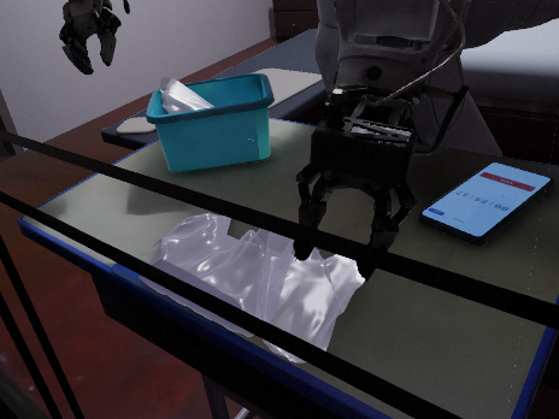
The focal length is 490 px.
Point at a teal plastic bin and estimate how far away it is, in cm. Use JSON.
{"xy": [193, 151], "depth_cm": 75.1}
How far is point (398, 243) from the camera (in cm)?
54.6
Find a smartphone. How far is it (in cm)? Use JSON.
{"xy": [501, 196], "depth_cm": 57.4}
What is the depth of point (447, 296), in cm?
46.8
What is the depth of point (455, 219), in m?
0.551
